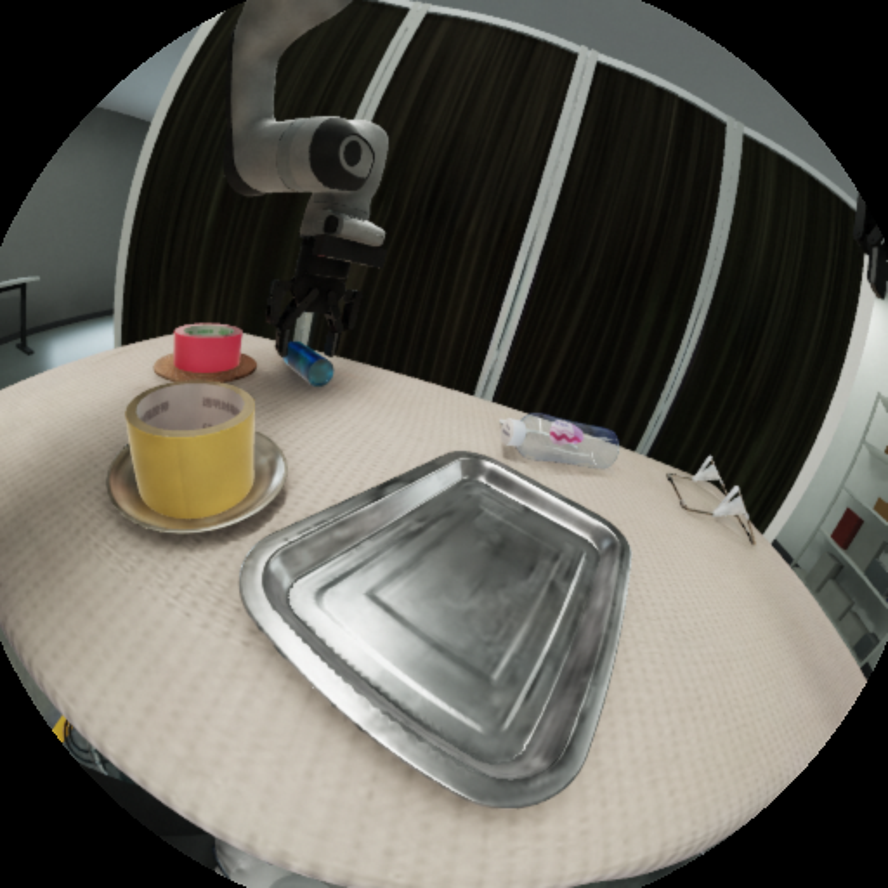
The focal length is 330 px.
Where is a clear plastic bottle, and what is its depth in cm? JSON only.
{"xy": [599, 453], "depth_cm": 40.1}
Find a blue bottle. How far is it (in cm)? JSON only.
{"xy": [304, 365], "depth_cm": 40.3}
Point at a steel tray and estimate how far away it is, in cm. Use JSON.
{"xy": [493, 614], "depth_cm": 17.5}
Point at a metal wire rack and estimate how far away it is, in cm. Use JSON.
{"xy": [711, 470], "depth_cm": 51.8}
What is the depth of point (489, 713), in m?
0.117
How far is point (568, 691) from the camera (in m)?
0.127
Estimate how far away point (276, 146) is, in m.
0.219
